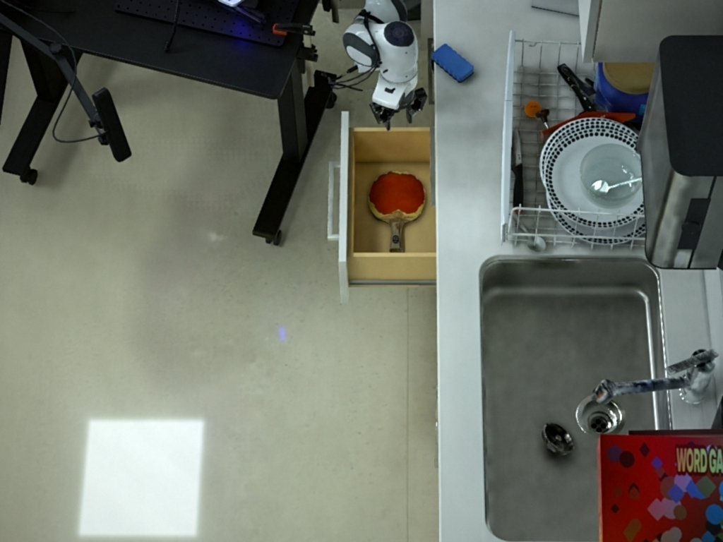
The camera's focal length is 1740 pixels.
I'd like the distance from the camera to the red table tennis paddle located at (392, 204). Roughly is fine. approximately 4.6 m
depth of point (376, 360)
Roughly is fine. approximately 4.9 m
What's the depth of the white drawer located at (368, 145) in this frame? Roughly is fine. approximately 4.6 m
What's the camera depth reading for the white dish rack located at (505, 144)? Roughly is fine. approximately 4.1 m
